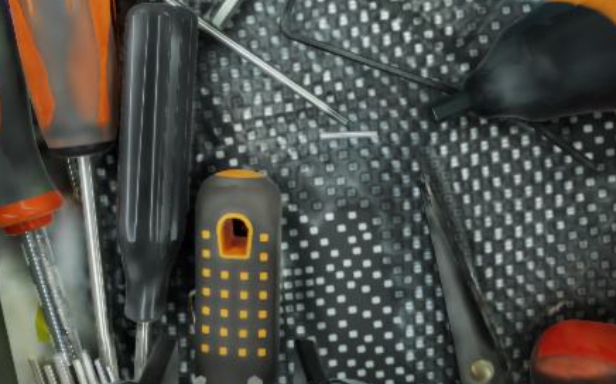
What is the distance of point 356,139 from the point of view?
201mm

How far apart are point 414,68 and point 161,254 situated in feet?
0.357

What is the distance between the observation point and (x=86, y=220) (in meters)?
0.181

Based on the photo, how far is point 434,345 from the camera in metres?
0.214

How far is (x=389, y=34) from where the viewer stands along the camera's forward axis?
197 mm

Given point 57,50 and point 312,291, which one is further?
point 312,291

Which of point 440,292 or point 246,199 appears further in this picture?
point 440,292

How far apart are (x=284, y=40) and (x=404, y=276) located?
0.096 m

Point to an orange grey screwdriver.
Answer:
(61, 28)

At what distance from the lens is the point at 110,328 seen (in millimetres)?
188

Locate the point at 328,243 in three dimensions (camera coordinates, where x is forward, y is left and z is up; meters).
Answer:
(0.205, -0.007, -0.019)

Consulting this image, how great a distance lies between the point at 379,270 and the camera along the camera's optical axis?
0.208 metres

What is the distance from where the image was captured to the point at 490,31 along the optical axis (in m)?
0.200

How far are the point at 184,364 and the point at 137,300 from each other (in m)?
0.041

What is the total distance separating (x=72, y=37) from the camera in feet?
0.521

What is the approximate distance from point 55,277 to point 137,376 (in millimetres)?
44

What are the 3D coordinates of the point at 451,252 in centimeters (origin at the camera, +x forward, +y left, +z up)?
(20.3, -5.0, -2.1)
